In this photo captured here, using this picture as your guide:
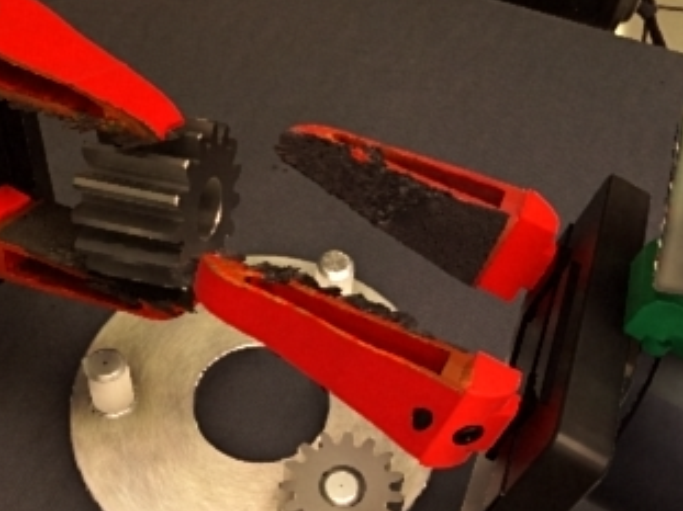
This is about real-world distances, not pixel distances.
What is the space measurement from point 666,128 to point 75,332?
29.3 centimetres

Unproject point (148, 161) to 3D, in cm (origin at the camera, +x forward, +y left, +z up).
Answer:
(24.0, 4.3, 2.1)

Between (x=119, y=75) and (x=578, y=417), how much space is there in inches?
5.10

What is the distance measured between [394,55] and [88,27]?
5.74 inches

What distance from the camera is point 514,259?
0.275m

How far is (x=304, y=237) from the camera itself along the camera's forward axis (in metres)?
0.444

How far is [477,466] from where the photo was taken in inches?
9.66

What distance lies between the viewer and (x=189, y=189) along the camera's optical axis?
242 mm

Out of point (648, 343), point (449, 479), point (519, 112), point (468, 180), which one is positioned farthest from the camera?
point (519, 112)

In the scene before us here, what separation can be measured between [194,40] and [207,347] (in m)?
0.180

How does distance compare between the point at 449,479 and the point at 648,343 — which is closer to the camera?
the point at 648,343

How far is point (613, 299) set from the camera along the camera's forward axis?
9.17 inches

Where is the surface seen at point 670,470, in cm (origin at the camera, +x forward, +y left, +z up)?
(22.5, -7.5, -4.9)

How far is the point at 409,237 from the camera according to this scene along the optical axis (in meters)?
0.280

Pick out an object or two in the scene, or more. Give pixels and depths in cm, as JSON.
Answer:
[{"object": "steel gear", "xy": [293, 501], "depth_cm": 33.4}]

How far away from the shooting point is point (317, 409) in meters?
0.393

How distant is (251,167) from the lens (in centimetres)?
46.6
